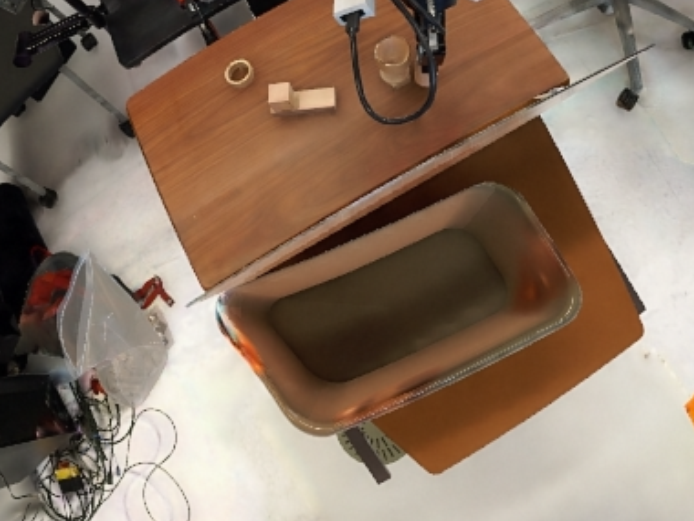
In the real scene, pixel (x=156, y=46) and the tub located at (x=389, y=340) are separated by 62.7 centimetres, point to point.
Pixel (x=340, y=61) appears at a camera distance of 69.1 centimetres.
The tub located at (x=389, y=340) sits 76.5 centimetres from the camera.
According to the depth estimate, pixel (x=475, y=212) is 70.4 centimetres from the camera.
